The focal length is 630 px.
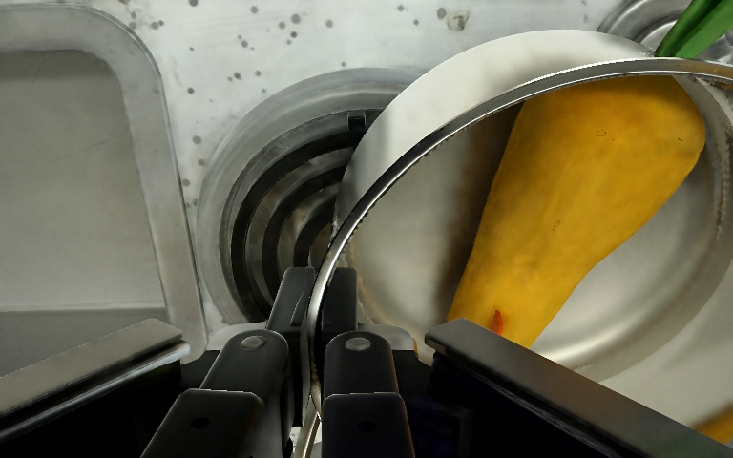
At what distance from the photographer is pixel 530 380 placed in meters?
0.094

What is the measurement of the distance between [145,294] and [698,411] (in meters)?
0.264

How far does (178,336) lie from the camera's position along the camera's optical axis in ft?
0.351

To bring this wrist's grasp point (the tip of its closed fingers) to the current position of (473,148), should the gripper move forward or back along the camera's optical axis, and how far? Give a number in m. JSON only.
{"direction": "forward", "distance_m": 0.021}

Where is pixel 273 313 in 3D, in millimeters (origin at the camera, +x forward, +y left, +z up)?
(130, 19, -18)

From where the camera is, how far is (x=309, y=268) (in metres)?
0.152

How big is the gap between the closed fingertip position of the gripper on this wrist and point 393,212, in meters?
0.042

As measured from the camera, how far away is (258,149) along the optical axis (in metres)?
0.216

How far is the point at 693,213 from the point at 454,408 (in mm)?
127

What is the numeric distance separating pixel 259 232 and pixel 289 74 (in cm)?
6.0

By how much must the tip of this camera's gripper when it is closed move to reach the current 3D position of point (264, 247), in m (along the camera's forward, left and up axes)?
(0.067, 0.026, 0.011)

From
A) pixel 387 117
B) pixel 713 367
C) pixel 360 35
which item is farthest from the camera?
pixel 360 35

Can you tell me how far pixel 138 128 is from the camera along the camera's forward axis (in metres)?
0.223

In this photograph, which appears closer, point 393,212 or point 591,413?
point 591,413

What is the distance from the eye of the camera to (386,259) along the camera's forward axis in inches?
7.75

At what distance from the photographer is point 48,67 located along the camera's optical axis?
28.1 cm

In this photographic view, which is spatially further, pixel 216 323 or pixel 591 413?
pixel 216 323

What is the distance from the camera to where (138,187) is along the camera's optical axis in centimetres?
30.7

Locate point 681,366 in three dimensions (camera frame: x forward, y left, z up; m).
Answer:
(0.190, -0.095, -0.042)

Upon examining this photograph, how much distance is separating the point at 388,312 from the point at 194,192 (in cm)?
8.9

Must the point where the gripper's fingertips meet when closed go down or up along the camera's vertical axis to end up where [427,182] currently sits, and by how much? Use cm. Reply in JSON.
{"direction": "up", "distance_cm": 3.2}

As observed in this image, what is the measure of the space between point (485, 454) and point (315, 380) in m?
0.048

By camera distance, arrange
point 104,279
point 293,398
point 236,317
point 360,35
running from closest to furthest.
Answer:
point 293,398
point 360,35
point 236,317
point 104,279

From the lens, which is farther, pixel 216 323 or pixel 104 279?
pixel 104 279

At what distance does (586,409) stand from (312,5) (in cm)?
16.2

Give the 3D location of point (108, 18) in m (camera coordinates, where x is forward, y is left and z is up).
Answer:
(0.206, 0.085, 0.069)

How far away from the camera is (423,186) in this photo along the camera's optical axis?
7.29 inches
